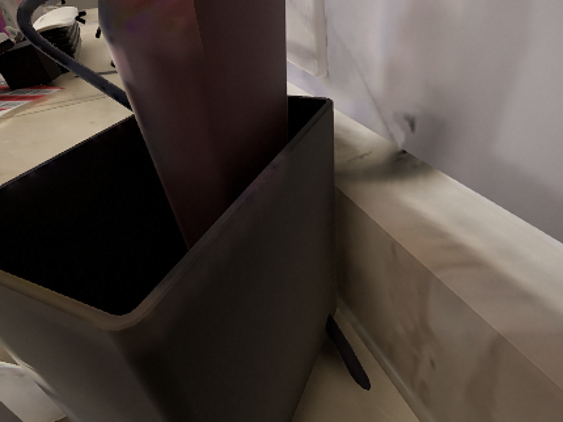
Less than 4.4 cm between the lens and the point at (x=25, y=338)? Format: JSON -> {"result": false}
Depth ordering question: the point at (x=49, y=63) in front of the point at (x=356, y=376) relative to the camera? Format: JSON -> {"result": false}
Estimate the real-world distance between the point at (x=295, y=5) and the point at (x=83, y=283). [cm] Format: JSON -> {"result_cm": 12.4}
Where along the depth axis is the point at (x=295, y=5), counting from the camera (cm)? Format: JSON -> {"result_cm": 14.1}
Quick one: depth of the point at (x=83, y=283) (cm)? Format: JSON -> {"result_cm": 10.6}
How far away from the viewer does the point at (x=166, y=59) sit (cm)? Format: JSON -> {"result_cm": 6.9}
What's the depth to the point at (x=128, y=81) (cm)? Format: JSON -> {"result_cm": 7.8}
